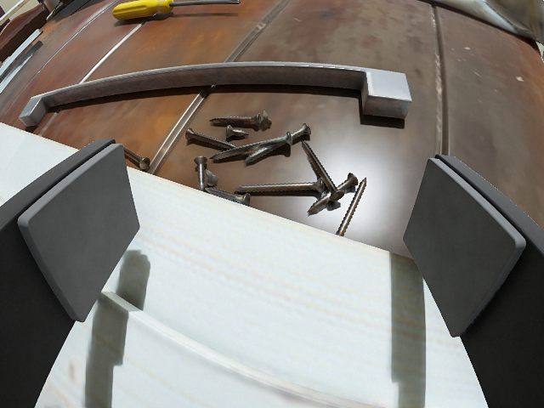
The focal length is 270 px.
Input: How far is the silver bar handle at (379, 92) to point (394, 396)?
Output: The distance is about 0.122 metres.
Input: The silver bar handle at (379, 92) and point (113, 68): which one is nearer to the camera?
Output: Going with the silver bar handle at (379, 92).
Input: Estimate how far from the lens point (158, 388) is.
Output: Roughly 0.059 metres from the viewpoint.
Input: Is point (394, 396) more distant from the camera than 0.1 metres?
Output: No.
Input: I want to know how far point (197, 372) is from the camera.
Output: It's roughly 0.061 metres from the lens.
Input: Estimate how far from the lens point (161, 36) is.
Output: Its depth is about 0.183 metres.
